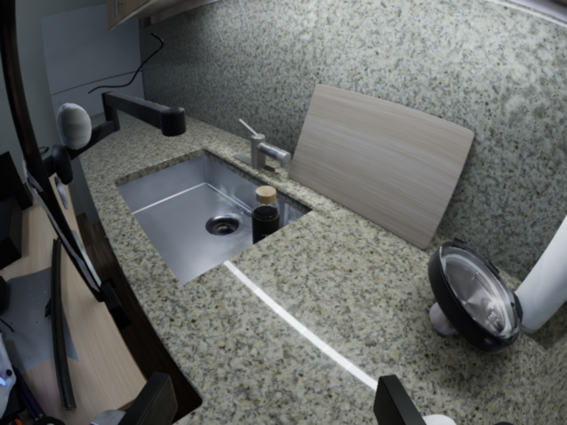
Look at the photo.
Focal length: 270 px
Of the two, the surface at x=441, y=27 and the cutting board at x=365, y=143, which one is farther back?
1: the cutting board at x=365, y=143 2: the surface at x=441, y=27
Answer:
1: the cutting board at x=365, y=143
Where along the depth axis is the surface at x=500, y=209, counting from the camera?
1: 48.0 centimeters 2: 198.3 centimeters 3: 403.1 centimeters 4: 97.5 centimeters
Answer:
1: 48.0 centimeters
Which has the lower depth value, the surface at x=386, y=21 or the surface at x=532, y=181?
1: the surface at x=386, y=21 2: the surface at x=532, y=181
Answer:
2: the surface at x=532, y=181
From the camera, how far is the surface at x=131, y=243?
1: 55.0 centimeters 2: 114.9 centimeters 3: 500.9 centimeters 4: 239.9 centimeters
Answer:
1: 55.0 centimeters
